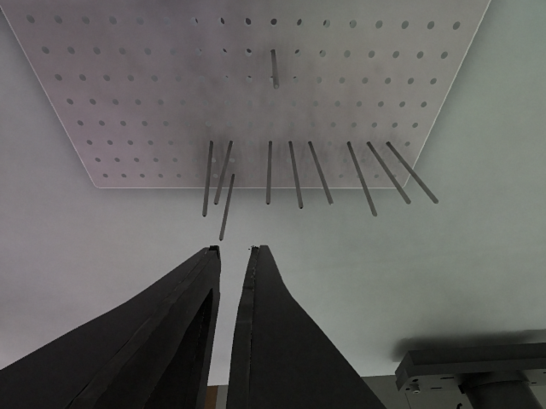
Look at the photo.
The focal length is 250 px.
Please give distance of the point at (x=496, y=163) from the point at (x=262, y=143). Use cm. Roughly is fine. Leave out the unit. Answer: 14
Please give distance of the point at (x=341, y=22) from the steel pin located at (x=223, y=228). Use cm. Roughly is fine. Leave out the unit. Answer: 9
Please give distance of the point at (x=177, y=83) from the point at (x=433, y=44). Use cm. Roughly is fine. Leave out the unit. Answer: 11
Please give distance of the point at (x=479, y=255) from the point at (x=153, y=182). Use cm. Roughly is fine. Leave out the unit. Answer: 25
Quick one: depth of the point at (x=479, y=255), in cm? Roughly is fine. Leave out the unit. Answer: 21
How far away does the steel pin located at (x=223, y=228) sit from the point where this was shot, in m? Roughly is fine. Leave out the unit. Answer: 0.10
